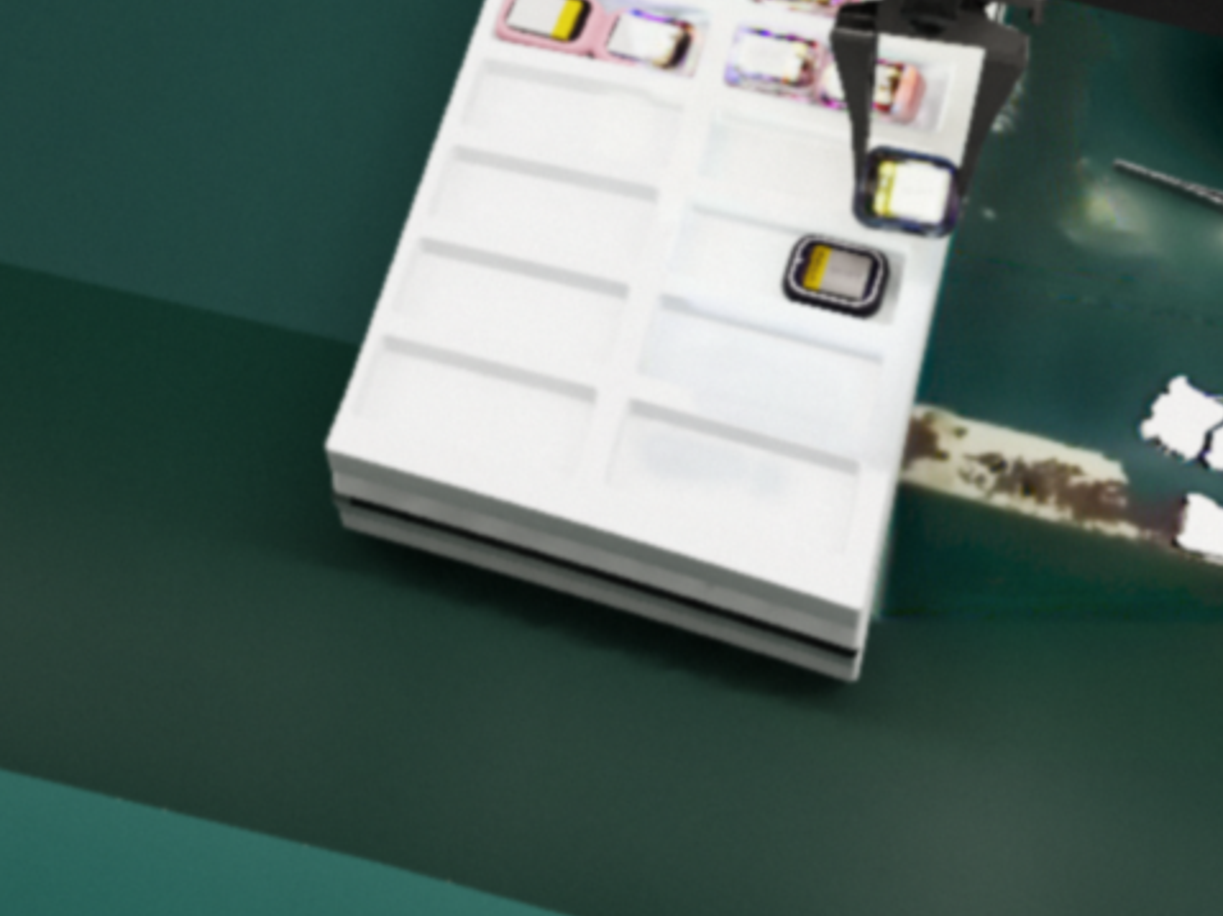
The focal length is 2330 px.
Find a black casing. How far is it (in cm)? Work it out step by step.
Position in the image: (840, 277)
Edges: (788, 263), (887, 289)
Size in pixels = sqrt((887 - 788)**2 + (289 - 263)**2) = 102 px
Physical size ~ 5.0 cm
Depth = focal length * physical size / size in pixels = 2330 * 5.0 / 102 = 114.2 cm
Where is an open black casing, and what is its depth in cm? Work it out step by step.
Position in the image: (917, 177)
Edges: (854, 183), (961, 201)
Size in pixels = sqrt((961 - 854)**2 + (201 - 183)**2) = 109 px
Physical size ~ 5.2 cm
Depth = focal length * physical size / size in pixels = 2330 * 5.2 / 109 = 111.2 cm
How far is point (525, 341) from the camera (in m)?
1.115
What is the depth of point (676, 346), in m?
1.119
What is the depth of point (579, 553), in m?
1.072
